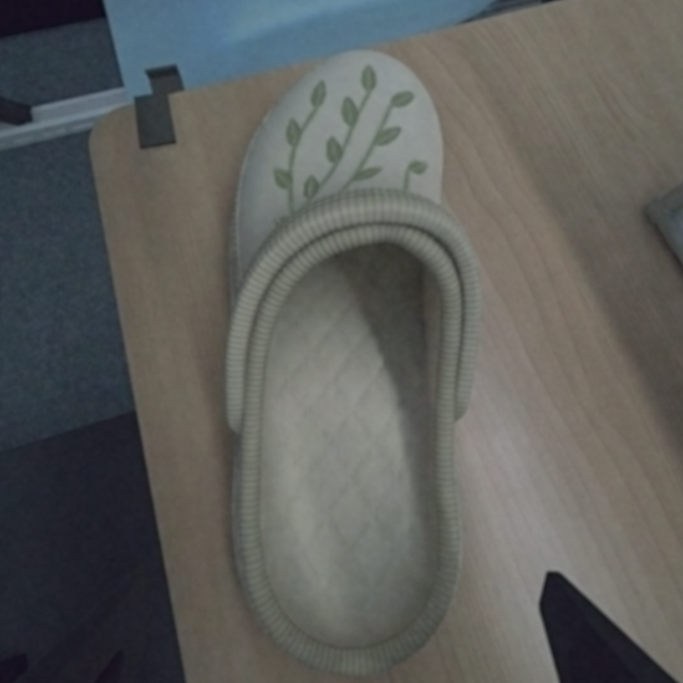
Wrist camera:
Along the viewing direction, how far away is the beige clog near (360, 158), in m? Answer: 0.171 metres
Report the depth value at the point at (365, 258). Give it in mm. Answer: 208 millimetres
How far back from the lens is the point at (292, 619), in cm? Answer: 15.7 centimetres
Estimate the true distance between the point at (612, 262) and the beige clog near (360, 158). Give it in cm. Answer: 15.9 centimetres
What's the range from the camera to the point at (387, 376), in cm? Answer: 18.7 centimetres
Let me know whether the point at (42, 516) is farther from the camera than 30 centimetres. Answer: Yes
